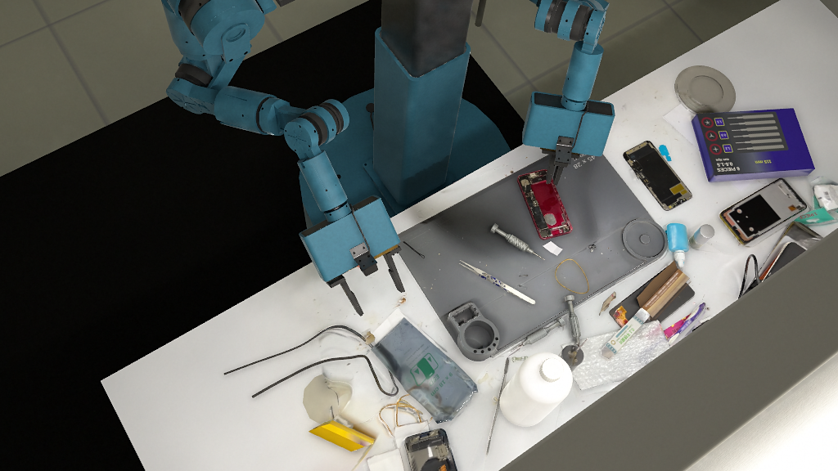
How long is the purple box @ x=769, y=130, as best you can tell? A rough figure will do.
0.2 metres
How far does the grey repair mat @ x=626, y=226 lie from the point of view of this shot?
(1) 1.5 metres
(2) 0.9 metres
(1)
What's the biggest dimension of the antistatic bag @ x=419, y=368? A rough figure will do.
0.2 metres
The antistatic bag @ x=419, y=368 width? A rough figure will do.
0.1 metres
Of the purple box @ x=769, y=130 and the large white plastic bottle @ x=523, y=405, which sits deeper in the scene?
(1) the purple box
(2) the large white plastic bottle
(1)
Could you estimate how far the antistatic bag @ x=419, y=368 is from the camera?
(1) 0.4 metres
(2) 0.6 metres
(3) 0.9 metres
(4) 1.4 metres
(4)
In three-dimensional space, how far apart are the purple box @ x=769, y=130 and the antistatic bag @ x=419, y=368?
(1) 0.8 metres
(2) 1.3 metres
(1)
